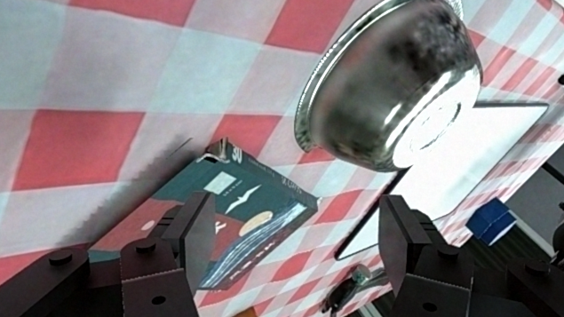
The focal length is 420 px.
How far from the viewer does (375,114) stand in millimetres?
218

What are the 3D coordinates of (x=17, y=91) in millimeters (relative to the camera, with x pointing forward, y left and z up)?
(137, 86, 23)

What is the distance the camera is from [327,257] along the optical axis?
0.483 metres

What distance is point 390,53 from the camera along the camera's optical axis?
20.9cm

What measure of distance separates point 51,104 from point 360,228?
0.359 metres

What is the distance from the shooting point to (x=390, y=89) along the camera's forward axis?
8.33 inches

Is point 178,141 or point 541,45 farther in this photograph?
point 541,45

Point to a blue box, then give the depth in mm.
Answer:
(483, 224), 859 mm

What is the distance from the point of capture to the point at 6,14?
117 millimetres

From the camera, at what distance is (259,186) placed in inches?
10.12

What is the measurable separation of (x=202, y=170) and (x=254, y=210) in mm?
75

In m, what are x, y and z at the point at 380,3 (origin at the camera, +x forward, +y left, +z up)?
(0.206, -0.050, 0.079)

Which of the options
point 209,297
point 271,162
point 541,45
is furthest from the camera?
point 541,45

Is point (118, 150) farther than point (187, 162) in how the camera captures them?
No

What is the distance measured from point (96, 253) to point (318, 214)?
202mm

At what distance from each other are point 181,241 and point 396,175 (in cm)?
33.4

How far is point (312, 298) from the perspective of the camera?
0.580 metres

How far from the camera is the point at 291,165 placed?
0.280 meters
